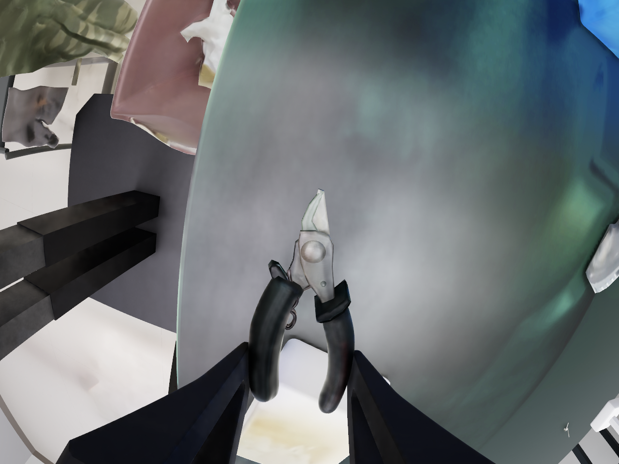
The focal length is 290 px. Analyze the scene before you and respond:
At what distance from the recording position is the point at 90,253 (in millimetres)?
446

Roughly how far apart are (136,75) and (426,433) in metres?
0.320

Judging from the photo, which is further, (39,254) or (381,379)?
(39,254)

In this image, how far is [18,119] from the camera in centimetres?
36.6

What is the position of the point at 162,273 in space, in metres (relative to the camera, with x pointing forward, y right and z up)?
(0.664, -0.377, -0.107)

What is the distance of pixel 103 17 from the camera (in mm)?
416

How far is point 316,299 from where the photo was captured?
95mm

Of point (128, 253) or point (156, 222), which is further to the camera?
point (156, 222)

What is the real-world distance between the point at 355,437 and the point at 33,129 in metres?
0.781

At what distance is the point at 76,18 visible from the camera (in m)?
0.349

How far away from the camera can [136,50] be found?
0.656 ft

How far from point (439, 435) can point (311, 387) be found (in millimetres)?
104

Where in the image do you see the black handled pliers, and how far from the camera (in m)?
(316, 240), 0.084 m

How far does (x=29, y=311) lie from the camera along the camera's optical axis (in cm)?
25.5

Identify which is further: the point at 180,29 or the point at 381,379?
the point at 180,29

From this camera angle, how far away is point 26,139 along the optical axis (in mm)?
406

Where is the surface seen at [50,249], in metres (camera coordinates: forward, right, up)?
(0.291, -0.370, -0.025)

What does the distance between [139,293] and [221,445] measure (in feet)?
2.496
